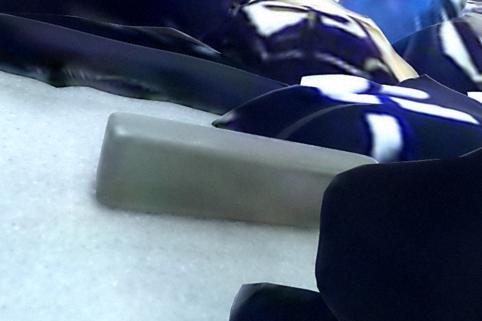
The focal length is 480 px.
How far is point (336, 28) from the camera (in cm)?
80.5
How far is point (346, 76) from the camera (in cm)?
73.8
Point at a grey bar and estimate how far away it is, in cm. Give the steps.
Pixel: (284, 187)
Edges: (227, 219), (243, 132)
Size in the image = √((243 − 227)² + (219 − 132)²) = 88 px
Actual size ≈ 8.3 cm
Depth = focal length × actual size ÷ size in the image = 480 × 8.3 ÷ 88 = 45.3 cm
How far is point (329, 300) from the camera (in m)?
0.193
